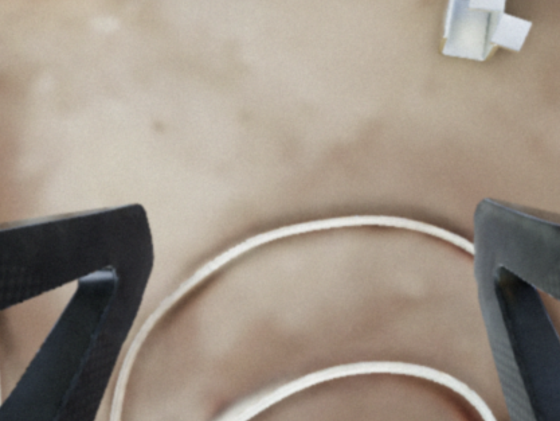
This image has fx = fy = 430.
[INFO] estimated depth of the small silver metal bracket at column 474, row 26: 198 mm
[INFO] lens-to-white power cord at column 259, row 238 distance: 200 mm
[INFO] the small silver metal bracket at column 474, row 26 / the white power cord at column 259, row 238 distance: 148 mm
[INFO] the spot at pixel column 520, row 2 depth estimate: 198 mm
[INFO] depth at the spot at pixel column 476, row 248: 84 mm
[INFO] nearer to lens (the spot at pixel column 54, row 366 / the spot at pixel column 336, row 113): The spot at pixel column 54, row 366
